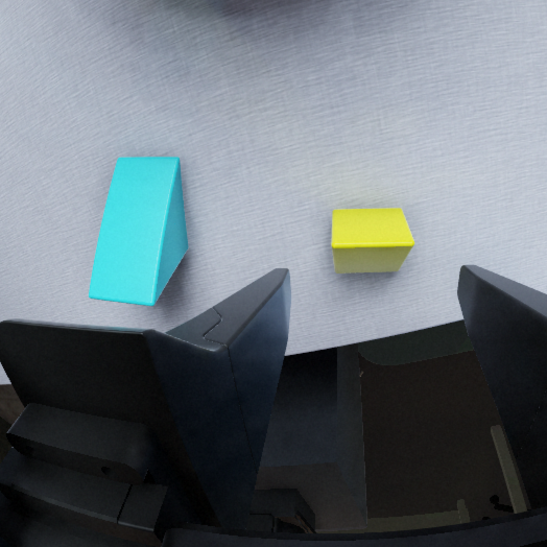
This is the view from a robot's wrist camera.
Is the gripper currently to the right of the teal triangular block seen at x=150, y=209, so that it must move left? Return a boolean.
True
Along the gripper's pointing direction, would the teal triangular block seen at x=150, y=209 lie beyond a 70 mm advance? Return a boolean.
False
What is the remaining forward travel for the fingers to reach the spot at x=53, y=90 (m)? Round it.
0.04
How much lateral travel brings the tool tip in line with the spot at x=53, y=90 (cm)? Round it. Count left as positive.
+13
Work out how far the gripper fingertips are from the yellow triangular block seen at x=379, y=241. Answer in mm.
17
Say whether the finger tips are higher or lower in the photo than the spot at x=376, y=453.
Higher
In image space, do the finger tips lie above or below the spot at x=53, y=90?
Below
